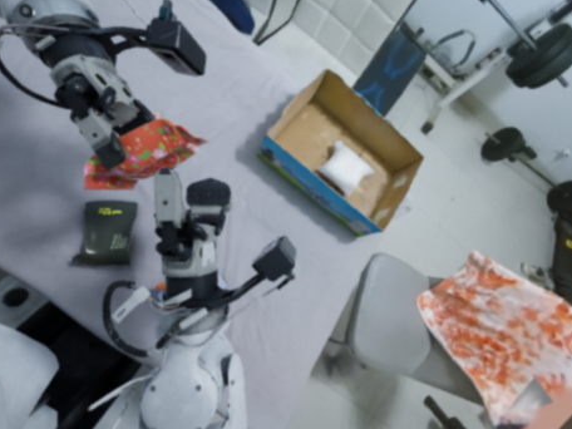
What is the distance between the camera and the point at (172, 248) (metres)?

0.270 m

How far off is the white pouch located at (345, 168) from whoever took this picture (metres)?

0.668 m

what depth is the black wipes pack located at (100, 227) at
Report lengths in metres.

0.524 m

What's the z-distance of the red floral wipes pack located at (154, 148) from the camera (metres)?

0.294 m

What's the camera depth reading for the point at (37, 215) (metres)?

0.511 m

how far is the black wipes pack located at (100, 227) from the white pouch located at (345, 168) in real life
Report lengths in metres.

0.526 m

